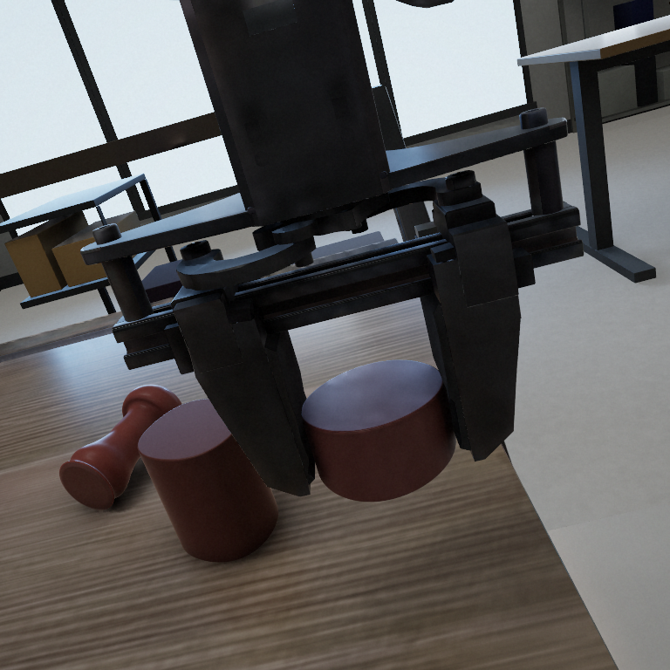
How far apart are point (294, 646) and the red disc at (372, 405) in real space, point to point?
Approx. 6.9 centimeters
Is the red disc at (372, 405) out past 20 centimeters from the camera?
No
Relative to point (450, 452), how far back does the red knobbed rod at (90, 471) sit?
Approx. 8.8 centimeters
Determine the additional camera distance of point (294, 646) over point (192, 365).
Approx. 2.5 centimeters
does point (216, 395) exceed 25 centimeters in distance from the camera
No
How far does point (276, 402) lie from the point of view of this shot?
Approx. 13.1 centimeters
